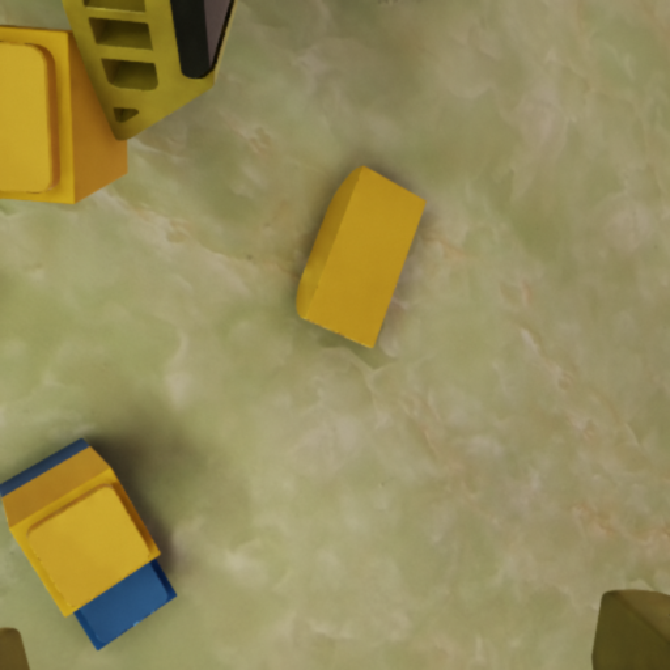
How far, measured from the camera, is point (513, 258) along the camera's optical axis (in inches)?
14.26

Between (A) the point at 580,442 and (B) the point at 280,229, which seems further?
(A) the point at 580,442

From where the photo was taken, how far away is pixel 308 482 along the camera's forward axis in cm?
31.9

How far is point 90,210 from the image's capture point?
27.7 centimetres

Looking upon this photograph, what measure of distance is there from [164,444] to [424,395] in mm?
117

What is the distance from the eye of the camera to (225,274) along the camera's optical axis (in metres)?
0.300

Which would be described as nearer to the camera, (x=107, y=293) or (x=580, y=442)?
(x=107, y=293)

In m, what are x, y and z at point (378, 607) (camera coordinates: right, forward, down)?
(0.019, 0.336, 0.119)

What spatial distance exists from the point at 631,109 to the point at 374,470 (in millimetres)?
226

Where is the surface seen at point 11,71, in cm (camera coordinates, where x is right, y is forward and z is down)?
(-5.8, 13.8, -4.7)

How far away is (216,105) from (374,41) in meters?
0.078

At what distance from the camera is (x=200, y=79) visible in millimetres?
151

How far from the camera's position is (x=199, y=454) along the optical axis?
0.298m

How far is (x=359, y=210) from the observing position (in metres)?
0.298

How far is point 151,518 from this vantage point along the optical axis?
0.953 ft

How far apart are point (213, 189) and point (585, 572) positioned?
0.866 ft

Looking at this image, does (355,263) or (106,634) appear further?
(355,263)
